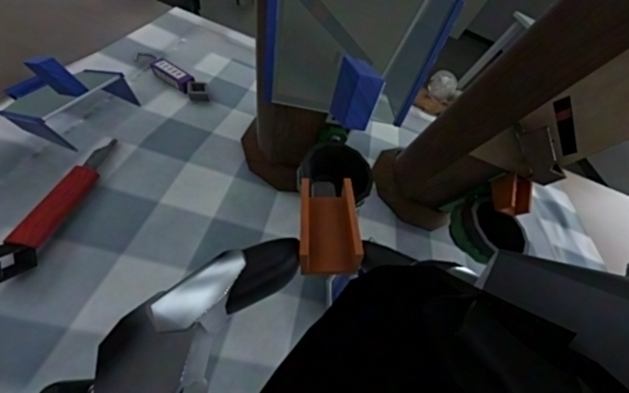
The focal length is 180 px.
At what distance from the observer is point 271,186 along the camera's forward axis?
22.9 cm

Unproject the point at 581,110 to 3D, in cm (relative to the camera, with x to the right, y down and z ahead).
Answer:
(18.1, -5.8, 12.5)

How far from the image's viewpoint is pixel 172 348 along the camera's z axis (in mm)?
41

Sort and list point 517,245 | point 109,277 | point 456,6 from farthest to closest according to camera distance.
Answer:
point 517,245, point 109,277, point 456,6

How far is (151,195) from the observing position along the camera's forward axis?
0.621ft

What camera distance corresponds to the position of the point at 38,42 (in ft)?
0.772

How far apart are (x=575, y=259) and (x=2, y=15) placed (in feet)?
3.043

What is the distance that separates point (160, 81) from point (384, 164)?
0.341 m

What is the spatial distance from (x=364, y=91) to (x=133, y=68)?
0.352m

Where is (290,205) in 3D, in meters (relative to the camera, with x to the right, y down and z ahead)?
(-0.030, 0.011, 0.225)

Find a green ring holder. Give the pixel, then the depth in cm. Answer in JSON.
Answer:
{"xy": [331, 131], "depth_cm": 16.9}

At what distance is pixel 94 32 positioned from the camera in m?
0.267

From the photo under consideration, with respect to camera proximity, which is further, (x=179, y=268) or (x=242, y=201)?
(x=242, y=201)

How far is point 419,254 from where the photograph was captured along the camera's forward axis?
241 millimetres

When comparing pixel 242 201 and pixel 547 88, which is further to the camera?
pixel 242 201

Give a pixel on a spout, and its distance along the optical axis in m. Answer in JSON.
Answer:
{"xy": [338, 253], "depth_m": 0.073}

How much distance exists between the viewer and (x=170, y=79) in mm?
248

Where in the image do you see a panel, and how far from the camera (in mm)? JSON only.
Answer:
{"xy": [34, 110], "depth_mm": 164}

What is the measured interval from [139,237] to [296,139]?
0.572 feet

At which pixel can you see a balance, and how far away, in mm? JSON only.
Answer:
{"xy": [160, 66], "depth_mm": 247}

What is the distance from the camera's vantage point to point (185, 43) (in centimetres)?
30.5
